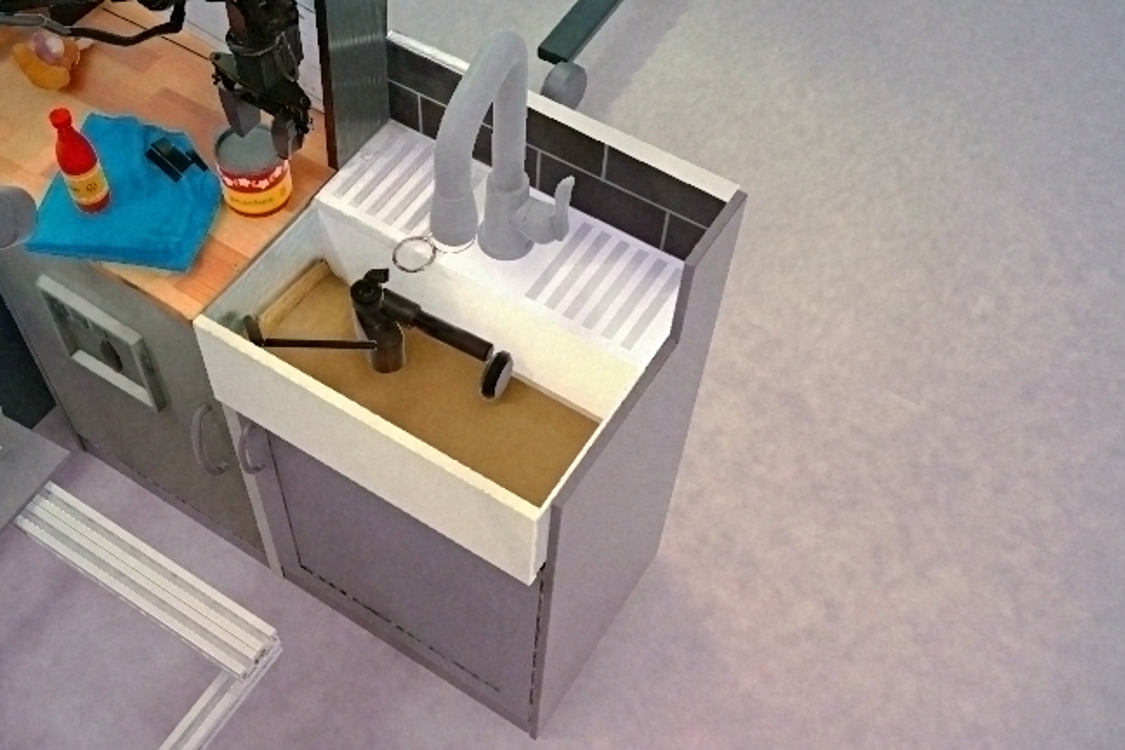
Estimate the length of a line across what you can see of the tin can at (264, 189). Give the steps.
True size ≈ 5.9 cm
Edges: (224, 193), (292, 187)
Size in the image = √((292 - 224)² + (193 - 187)²) = 68 px
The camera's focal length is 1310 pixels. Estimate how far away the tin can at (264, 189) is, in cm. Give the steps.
Depth = focal length · true size / size in the image = 1310 · 5.9 / 68 = 113.7 cm
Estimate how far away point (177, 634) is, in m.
0.920
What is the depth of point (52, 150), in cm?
118.8
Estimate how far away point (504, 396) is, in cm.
115.3
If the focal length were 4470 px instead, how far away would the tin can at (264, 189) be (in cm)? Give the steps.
Depth = focal length · true size / size in the image = 4470 · 5.9 / 68 = 387.8 cm
